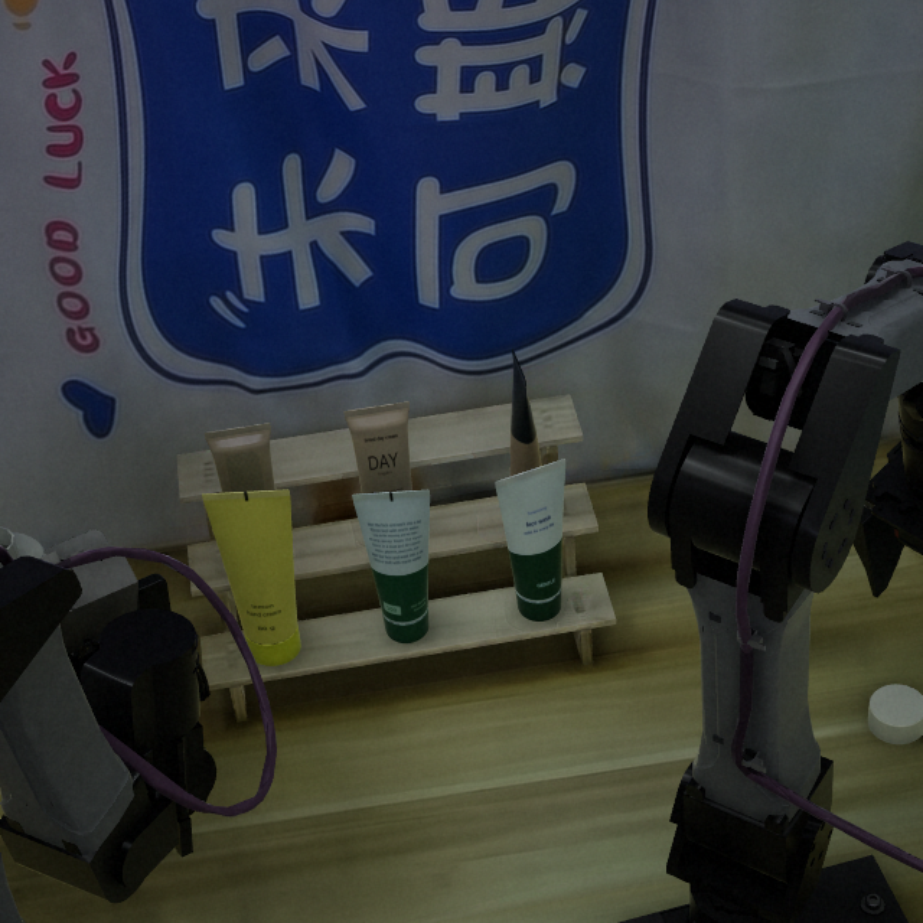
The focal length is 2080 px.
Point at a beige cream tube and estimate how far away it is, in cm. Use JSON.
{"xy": [390, 436], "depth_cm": 142.3}
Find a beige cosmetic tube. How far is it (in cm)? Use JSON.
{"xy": [250, 456], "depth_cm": 141.5}
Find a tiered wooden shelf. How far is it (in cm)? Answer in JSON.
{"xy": [359, 646], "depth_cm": 146.6}
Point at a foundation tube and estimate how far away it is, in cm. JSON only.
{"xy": [521, 450], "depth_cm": 144.5}
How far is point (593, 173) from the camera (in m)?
1.485
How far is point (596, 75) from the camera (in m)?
1.424
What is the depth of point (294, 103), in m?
1.402
